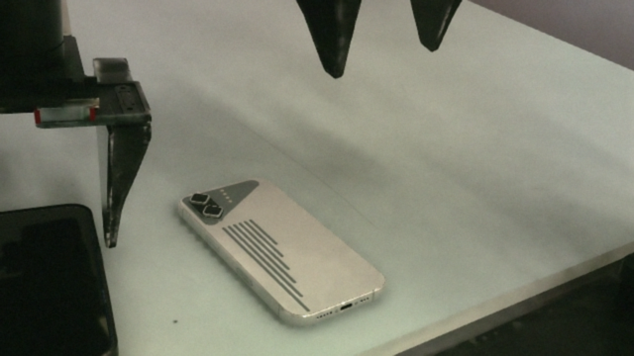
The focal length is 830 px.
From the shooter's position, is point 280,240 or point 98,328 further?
point 280,240

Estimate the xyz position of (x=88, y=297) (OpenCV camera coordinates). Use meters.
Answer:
(-0.123, 0.064, 0.446)

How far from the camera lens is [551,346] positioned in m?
0.46

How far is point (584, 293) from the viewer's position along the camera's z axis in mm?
505

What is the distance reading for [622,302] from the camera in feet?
1.64

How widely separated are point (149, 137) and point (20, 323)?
0.12 metres

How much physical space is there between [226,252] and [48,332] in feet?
0.39

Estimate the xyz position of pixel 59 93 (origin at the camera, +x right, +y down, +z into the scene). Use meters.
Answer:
(-0.136, -0.045, 0.437)

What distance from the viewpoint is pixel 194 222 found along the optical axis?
1.734 ft

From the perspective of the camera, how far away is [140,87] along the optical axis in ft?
1.58

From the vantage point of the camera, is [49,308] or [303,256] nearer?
[49,308]

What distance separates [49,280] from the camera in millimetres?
457

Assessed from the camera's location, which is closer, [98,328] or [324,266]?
[98,328]

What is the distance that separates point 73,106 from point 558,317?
0.30 m

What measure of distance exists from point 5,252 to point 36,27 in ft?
0.44

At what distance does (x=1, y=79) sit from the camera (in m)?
0.43

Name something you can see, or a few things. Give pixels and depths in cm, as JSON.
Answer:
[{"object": "black phone case", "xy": [112, 350], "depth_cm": 41.0}]

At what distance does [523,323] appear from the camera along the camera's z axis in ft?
1.55
